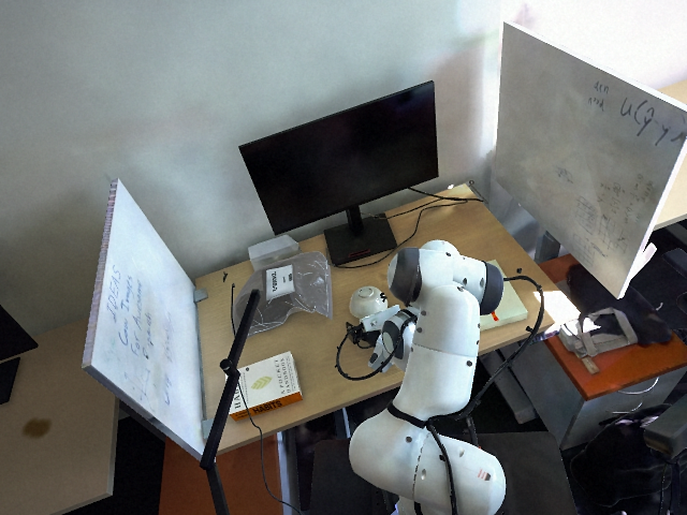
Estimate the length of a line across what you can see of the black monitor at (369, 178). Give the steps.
True span ≈ 61.2 cm
Endpoints: (266, 214), (437, 155)
Apparent span = sqrt((437 - 266)^2 + (214 - 155)^2) = 181 px
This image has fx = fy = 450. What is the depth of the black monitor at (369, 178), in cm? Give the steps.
Depth = focal length * true span / apparent span = 450 * 61.2 / 181 = 152.2 cm
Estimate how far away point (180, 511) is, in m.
1.444
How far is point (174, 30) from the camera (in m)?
1.227
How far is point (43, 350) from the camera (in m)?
1.683
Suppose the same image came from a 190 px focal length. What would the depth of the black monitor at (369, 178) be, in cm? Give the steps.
Depth = focal length * true span / apparent span = 190 * 61.2 / 181 = 64.2 cm
